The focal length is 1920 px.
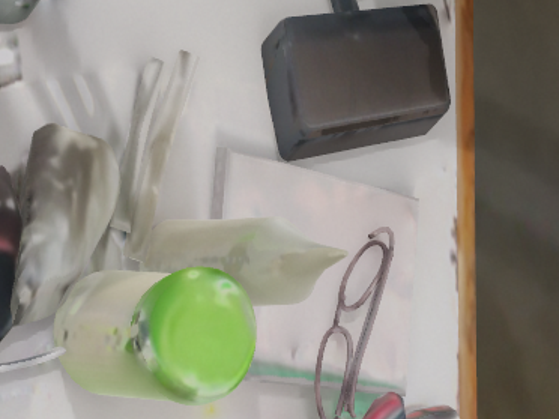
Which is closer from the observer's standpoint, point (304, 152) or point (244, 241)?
point (244, 241)

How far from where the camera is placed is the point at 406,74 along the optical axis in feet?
4.494

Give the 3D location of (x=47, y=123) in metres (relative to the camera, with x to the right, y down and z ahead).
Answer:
(-0.140, -0.052, 1.159)

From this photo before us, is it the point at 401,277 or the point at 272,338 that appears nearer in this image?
the point at 272,338

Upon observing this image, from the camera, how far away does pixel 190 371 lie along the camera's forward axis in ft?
3.624

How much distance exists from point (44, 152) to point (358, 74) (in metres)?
0.277

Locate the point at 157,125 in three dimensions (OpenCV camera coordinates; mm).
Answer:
(-78, -54, 1224)

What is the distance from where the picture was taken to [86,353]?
1.132 meters

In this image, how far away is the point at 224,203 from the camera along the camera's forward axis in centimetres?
124.9

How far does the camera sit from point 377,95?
1343 mm

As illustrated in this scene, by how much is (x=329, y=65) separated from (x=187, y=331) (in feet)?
0.915

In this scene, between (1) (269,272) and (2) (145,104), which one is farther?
(2) (145,104)

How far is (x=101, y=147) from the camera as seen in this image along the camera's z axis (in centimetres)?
116.6

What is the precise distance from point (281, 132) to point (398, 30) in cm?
13.7

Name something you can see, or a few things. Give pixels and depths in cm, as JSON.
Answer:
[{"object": "white squeeze bottle", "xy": [244, 245], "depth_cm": 113.8}, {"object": "jar", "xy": [122, 329], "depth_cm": 110.7}, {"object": "dark grey box", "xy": [400, 65], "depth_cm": 136.7}]

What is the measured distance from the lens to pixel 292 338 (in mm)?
1285

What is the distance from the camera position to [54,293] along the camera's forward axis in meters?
1.132
